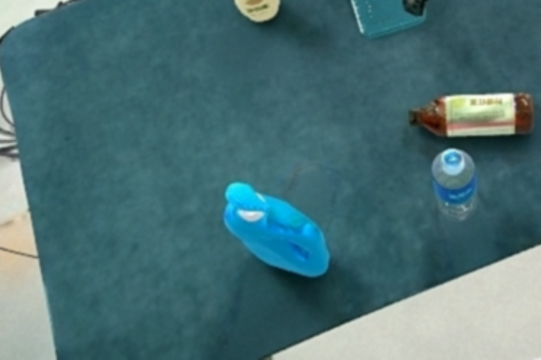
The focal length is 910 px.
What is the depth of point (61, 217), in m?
1.508
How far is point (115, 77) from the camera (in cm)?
161.0
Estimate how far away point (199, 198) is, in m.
1.493
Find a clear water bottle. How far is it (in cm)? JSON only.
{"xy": [451, 196], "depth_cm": 129.8}
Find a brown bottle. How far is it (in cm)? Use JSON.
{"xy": [468, 108], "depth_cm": 144.0}
